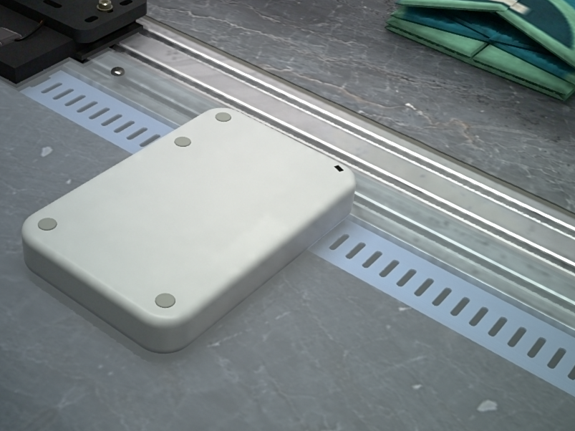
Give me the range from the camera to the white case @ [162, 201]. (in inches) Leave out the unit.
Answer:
20.6
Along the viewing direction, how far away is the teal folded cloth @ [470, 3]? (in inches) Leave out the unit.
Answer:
28.5
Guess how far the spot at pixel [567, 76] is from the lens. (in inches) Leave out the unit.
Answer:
27.3
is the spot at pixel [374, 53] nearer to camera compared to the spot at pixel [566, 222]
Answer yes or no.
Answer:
no
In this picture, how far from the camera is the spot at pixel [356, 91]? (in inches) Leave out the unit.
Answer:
26.8
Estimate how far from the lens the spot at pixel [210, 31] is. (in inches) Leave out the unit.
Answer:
28.7
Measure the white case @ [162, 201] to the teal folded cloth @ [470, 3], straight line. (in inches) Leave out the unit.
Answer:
12.6
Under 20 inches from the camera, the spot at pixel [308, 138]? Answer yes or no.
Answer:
no
